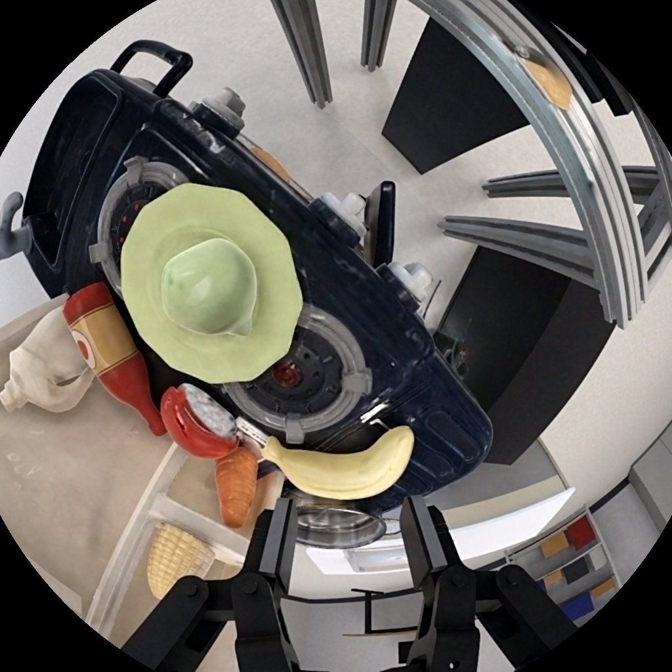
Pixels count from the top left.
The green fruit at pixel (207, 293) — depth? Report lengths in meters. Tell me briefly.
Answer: 0.075 m.
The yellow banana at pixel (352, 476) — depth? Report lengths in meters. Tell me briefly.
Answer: 0.139 m.
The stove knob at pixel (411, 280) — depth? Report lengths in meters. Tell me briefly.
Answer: 0.116 m.
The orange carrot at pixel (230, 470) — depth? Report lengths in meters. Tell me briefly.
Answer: 0.152 m.
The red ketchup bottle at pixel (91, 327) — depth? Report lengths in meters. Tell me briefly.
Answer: 0.101 m.
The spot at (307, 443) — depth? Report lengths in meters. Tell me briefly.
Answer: 0.162 m.
